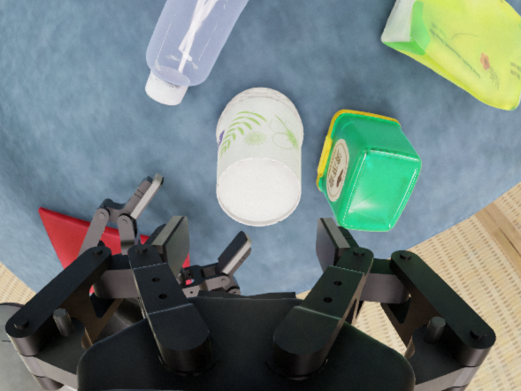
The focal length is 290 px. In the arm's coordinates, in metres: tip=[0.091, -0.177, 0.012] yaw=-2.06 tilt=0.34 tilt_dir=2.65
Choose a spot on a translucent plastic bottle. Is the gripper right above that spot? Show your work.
Translucent plastic bottle: pixel (195, 24)
Spot straight below the gripper: (253, 194)
Error right in the image ≈ -0.038 m
Error up in the image ≈ 0.100 m
Image right, in the arm's axes = (cos(yaw), sin(yaw)) = (cos(-2.06), sin(-2.06)) = (-0.470, -0.883)
Image up, in the arm's axes = (-sin(yaw), cos(yaw)) = (0.883, -0.470)
Move = error right × image right + error up × image up = -0.038 × (-0.470, -0.883) + 0.100 × (0.883, -0.470) = (0.106, -0.013) m
New position = tip + move = (0.091, -0.177) + (0.106, -0.013) = (0.197, -0.190) m
Distance to move = √(0.106² + (-0.013)²) = 0.107 m
Lined up (within 0.02 m)? 0.107 ≥ 0.02, so no
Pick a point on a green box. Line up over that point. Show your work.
Green box: pixel (368, 164)
Spot straight below the gripper: (253, 194)
Error right in the image ≈ 0.084 m
Error up in the image ≈ 0.005 m
Image right, in the arm's axes = (cos(yaw), sin(yaw)) = (cos(-2.06), sin(-2.06)) = (-0.470, -0.883)
Image up, in the arm's axes = (-sin(yaw), cos(yaw)) = (0.883, -0.470)
Move = error right × image right + error up × image up = 0.084 × (-0.470, -0.883) + 0.005 × (0.883, -0.470) = (-0.035, -0.077) m
New position = tip + move = (0.091, -0.177) + (-0.035, -0.077) = (0.056, -0.254) m
Distance to move = √((-0.035)² + (-0.077)²) = 0.085 m
Lined up to begin with (within 0.02 m)? 0.085 ≥ 0.02, so no
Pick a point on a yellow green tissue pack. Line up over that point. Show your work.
Yellow green tissue pack: pixel (497, 54)
Spot straight below the gripper: (253, 194)
Error right in the image ≈ 0.206 m
Error up in the image ≈ 0.101 m
Image right, in the arm's axes = (cos(yaw), sin(yaw)) = (cos(-2.06), sin(-2.06)) = (-0.470, -0.883)
Image up, in the arm's axes = (-sin(yaw), cos(yaw)) = (0.883, -0.470)
Move = error right × image right + error up × image up = 0.206 × (-0.470, -0.883) + 0.101 × (0.883, -0.470) = (-0.008, -0.229) m
New position = tip + move = (0.091, -0.177) + (-0.008, -0.229) = (0.083, -0.406) m
Distance to move = √((-0.008)² + (-0.229)²) = 0.229 m
Lined up to begin with (within 0.02 m)? 0.229 ≥ 0.02, so no
